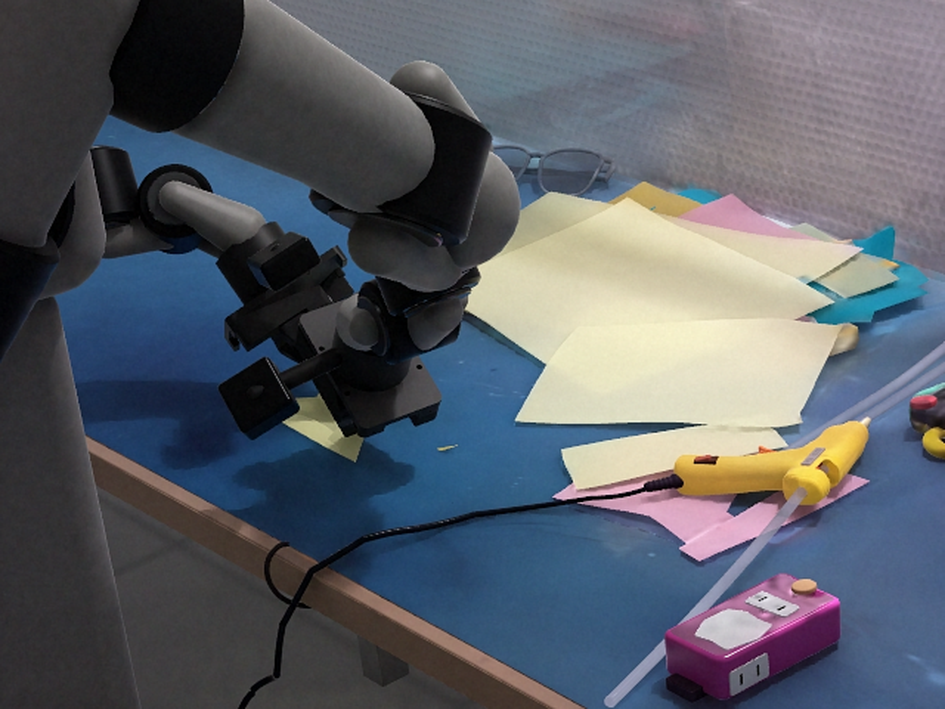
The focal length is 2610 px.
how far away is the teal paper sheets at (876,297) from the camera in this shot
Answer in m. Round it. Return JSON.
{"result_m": 2.0}
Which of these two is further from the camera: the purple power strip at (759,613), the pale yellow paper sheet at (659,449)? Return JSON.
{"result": "pale yellow paper sheet"}
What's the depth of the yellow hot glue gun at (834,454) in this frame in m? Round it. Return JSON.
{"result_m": 1.7}
